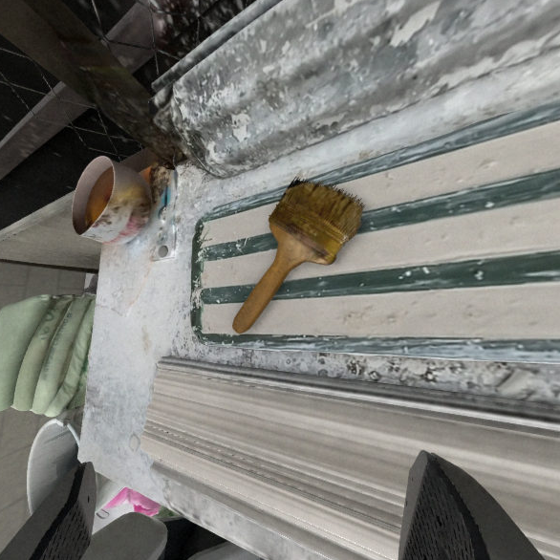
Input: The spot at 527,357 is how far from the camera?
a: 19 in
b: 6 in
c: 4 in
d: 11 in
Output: b
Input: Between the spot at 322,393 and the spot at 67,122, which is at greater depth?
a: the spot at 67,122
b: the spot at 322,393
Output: a
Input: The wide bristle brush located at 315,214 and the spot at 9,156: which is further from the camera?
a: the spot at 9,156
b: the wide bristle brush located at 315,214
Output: a
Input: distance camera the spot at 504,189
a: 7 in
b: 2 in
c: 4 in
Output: a
